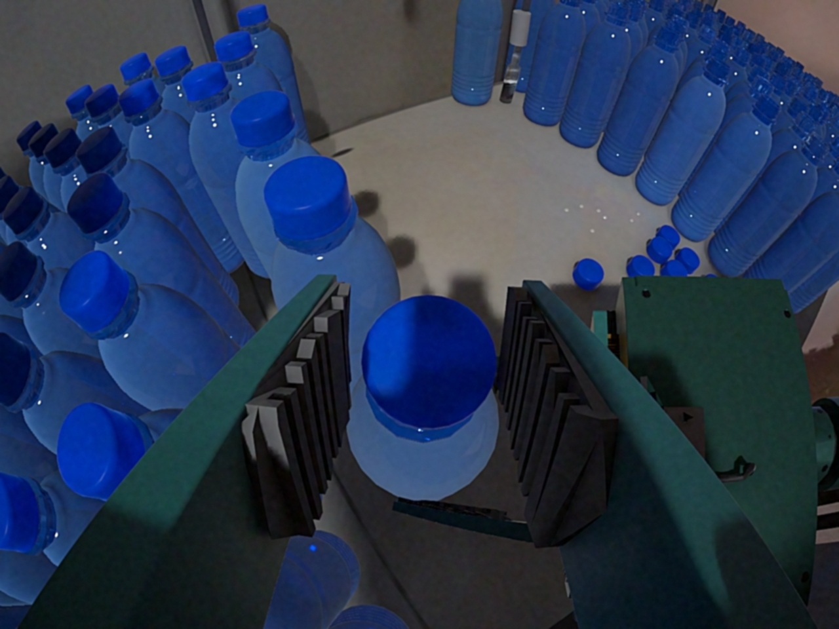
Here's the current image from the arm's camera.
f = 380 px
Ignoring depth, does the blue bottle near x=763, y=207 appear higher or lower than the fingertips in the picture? higher
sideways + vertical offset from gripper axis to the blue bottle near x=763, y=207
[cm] right: 33.8 and up: 3.0
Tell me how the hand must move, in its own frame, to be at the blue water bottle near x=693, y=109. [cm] right: 26.9, up: 11.6 and forward: 27.1
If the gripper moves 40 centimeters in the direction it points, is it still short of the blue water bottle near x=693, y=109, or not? no
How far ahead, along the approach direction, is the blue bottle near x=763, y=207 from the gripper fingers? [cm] 21.8
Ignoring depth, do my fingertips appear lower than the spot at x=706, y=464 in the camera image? no
